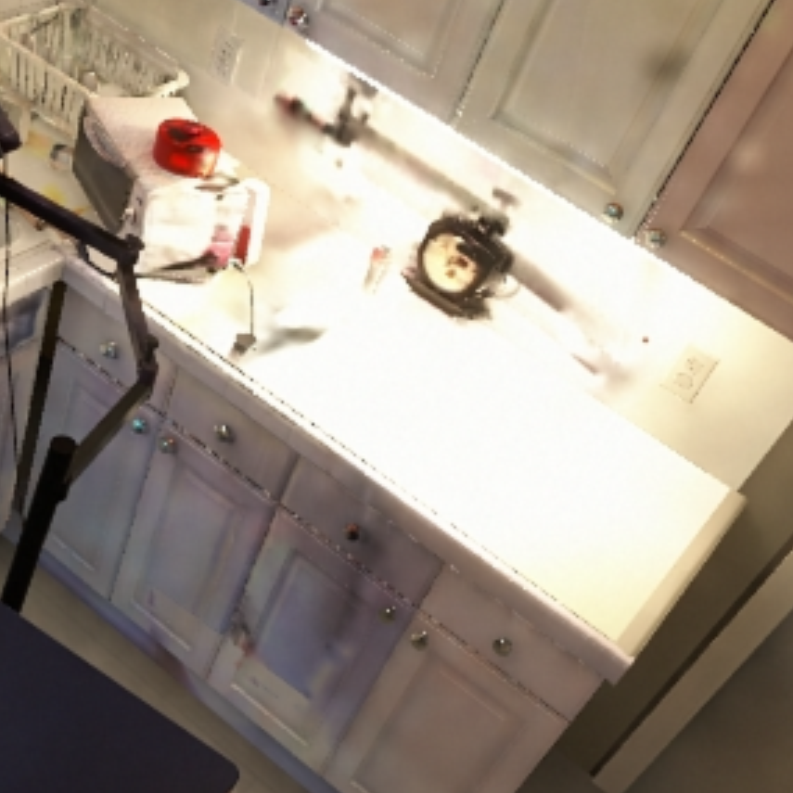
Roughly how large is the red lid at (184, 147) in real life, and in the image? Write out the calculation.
Physical span ≈ 12.8 cm
Endpoints: (153, 141), (219, 155)
Span in pixels = √((219 − 153)² + (155 − 141)²) = 67 px
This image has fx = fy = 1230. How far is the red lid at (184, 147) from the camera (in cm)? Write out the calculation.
Depth = focal length × physical span ÷ span in pixels = 1230 × 12.8 ÷ 67 = 235.0 cm
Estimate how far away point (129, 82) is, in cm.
288.5
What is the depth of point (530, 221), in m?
2.483
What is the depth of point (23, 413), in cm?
267.7
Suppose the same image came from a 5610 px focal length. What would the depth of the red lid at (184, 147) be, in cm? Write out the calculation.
Depth = focal length × physical span ÷ span in pixels = 5610 × 12.8 ÷ 67 = 1071.8 cm
